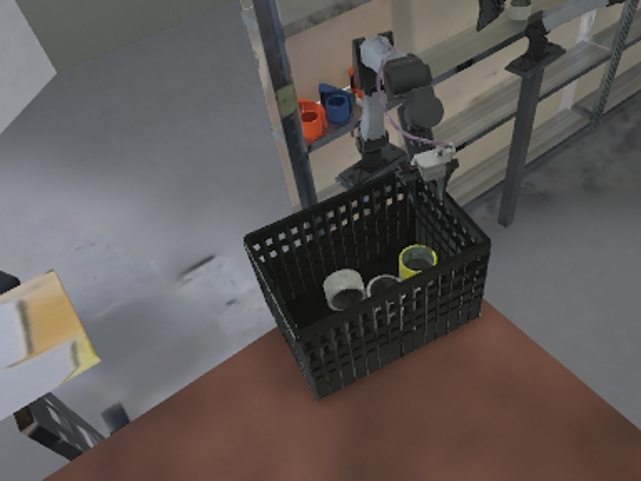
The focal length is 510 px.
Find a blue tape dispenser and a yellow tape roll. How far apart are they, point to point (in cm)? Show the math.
Blue tape dispenser: pixel (331, 104), depth ≈ 171.8 cm
Yellow tape roll: pixel (406, 256), depth ≈ 126.2 cm
Gap in the image plane ≈ 53.5 cm
Depth gap = 171.8 - 126.2 = 45.6 cm
Straight-line distance = √(gap in the image plane² + depth gap²) = √(53.5² + 45.6²) = 70.3 cm
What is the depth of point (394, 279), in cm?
124.9
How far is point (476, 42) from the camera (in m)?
1.948
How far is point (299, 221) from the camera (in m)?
1.133
